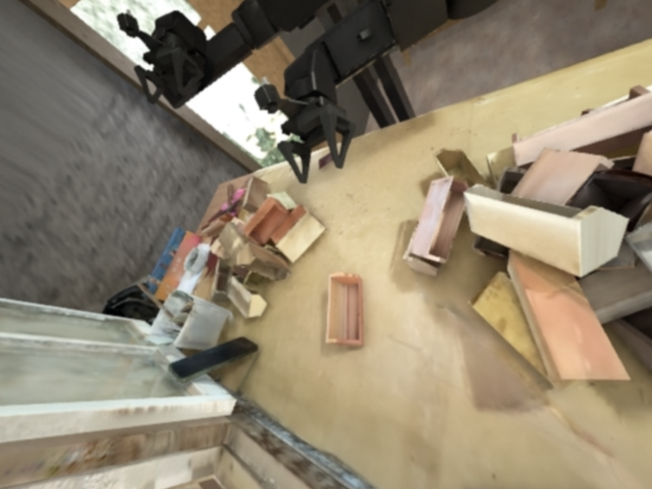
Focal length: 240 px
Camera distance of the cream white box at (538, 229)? about 214 mm
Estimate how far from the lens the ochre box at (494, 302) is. about 308 mm
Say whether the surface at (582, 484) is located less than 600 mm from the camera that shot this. yes
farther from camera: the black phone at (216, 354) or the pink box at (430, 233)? the black phone
